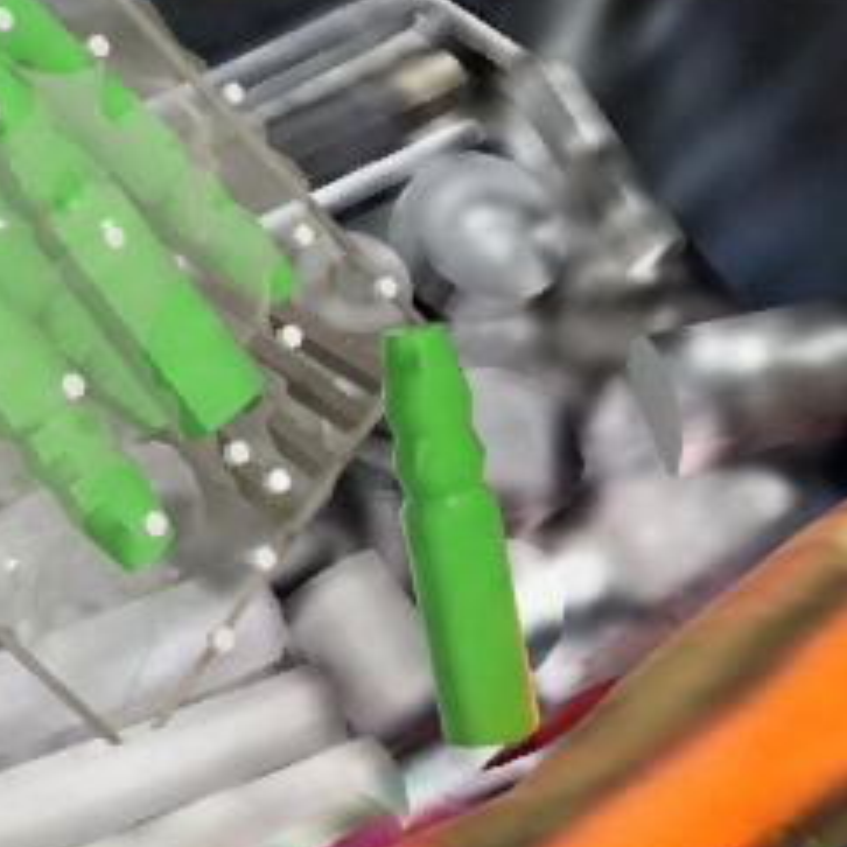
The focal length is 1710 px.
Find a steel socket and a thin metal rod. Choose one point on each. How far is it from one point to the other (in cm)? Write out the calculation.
Steel socket: pixel (820, 369), depth: about 13.3 cm
Thin metal rod: pixel (369, 190), depth: about 14.4 cm
Gap in the image plane: about 3.8 cm
Depth gap = 14.4 - 13.3 = 1.1 cm
Total distance = sqrt(gap in the image plane^2 + depth gap^2) = sqrt(3.8^2 + 1.1^2) = 4.0 cm
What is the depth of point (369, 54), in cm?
15.2
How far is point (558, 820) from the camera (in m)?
0.102
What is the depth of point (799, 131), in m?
0.137
